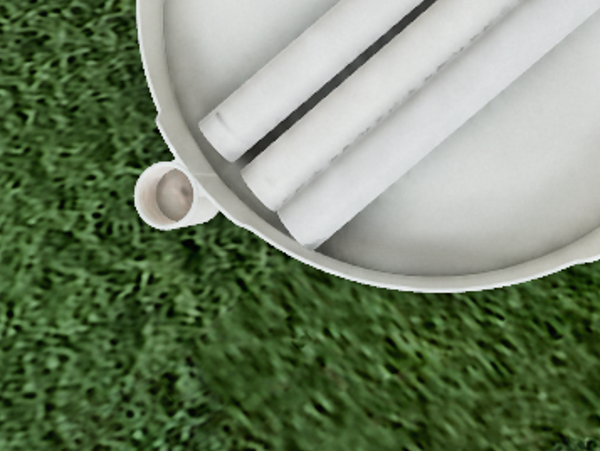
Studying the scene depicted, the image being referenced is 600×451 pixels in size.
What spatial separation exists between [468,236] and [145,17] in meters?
0.218

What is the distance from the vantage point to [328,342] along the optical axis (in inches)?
13.90

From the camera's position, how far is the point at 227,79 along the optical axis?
0.349 meters

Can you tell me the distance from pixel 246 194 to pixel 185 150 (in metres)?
0.046

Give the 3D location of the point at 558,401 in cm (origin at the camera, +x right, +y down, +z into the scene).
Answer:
(13.5, 8.8, 33.5)

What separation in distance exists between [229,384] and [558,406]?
178 millimetres

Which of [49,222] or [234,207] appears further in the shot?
[49,222]

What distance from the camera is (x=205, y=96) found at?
352 mm

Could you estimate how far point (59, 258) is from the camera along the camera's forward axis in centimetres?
37.7

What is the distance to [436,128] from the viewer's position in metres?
0.305

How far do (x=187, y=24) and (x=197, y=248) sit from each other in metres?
0.135

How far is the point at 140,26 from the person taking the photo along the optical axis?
321 mm

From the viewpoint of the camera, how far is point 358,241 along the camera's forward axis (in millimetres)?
344

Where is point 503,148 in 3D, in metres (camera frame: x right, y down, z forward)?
(0.111, -0.043, 0.327)

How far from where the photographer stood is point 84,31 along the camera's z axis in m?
0.365
